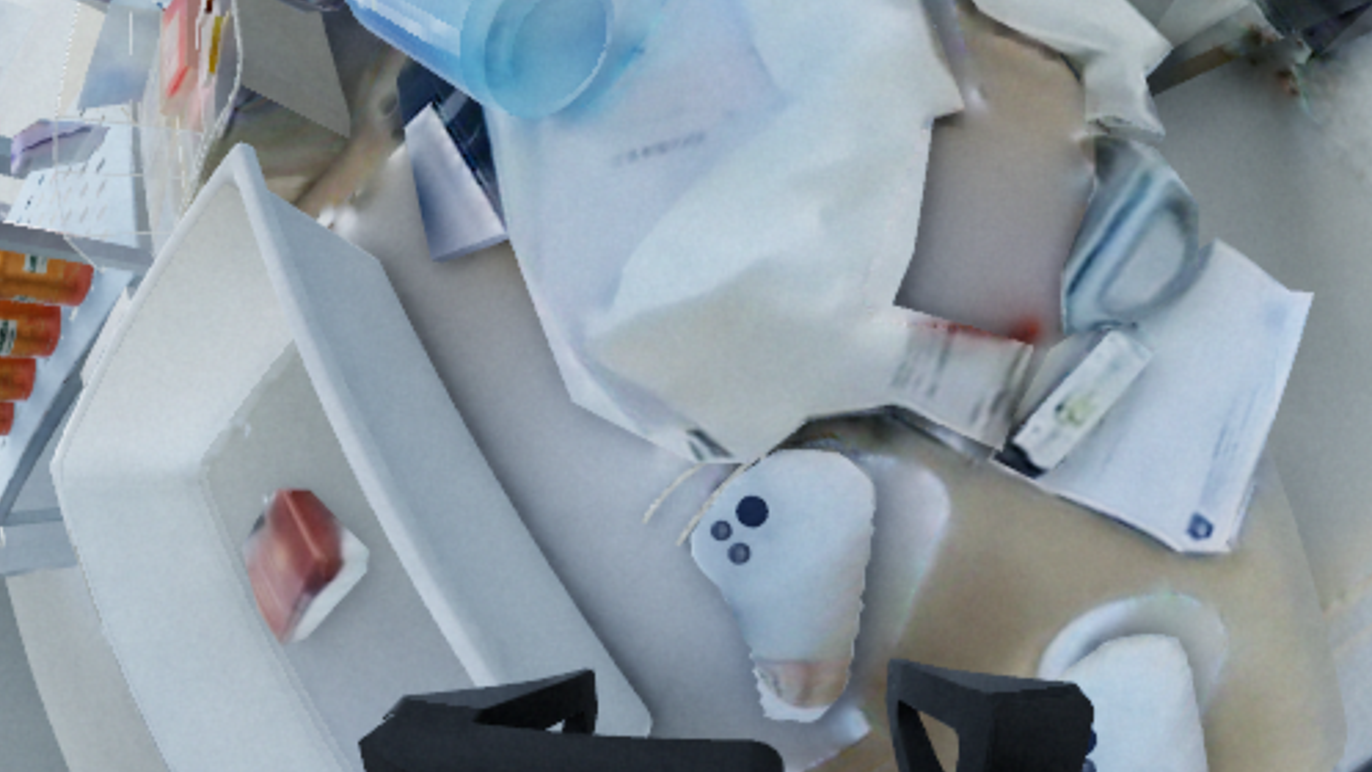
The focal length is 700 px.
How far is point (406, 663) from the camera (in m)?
0.357
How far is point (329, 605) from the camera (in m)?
0.359
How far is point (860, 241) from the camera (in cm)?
28.4
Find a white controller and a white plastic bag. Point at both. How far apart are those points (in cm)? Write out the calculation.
White controller: at (792, 511), depth ≈ 28.5 cm
White plastic bag: at (720, 334), depth ≈ 29.7 cm
Difference in the image plane ≈ 7.9 cm
Depth difference = 29.7 - 28.5 = 1.2 cm
Distance = sqrt(difference in the image plane^2 + depth difference^2) = sqrt(7.9^2 + 1.2^2) = 8.0 cm
